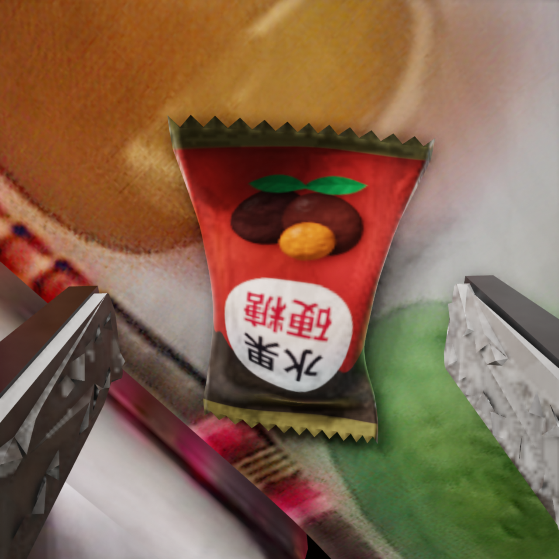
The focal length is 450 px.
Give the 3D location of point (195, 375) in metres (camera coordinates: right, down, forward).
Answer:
(-0.020, 0.023, 0.108)

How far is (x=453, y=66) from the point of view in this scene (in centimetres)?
7.9

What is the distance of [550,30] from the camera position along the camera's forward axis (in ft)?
0.249

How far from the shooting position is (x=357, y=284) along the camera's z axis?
0.267 feet

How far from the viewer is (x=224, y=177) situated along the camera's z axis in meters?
0.074

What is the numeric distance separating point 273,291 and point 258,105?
0.113ft

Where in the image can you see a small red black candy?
[295,312]

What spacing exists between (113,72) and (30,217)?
3.6 centimetres

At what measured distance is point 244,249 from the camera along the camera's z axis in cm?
8.3

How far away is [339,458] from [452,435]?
0.028 meters

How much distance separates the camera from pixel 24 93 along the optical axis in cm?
8.7

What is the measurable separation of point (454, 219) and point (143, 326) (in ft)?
0.232

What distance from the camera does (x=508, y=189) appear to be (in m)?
0.086

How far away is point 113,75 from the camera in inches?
3.31

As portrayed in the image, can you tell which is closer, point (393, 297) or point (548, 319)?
point (548, 319)

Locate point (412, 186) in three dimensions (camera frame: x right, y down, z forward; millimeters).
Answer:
(22, -16, 76)

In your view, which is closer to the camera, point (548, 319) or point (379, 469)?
point (548, 319)

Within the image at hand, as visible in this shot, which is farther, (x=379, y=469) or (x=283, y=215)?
(x=379, y=469)
